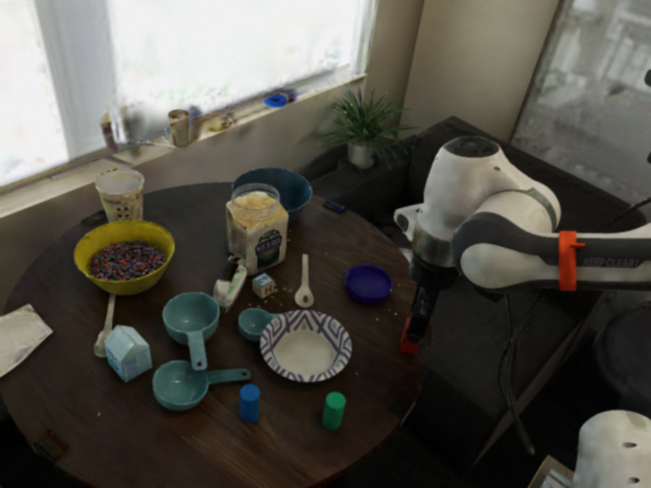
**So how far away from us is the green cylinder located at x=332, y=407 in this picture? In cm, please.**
Its depth is about 78.4 cm.

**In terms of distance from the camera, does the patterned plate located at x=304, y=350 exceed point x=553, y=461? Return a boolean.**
false

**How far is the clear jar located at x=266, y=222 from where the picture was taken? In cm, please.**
99.6 cm from the camera.

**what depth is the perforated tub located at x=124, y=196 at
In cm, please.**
It's roughly 102.8 cm from the lens.

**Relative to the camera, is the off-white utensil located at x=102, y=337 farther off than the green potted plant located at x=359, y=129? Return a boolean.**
false

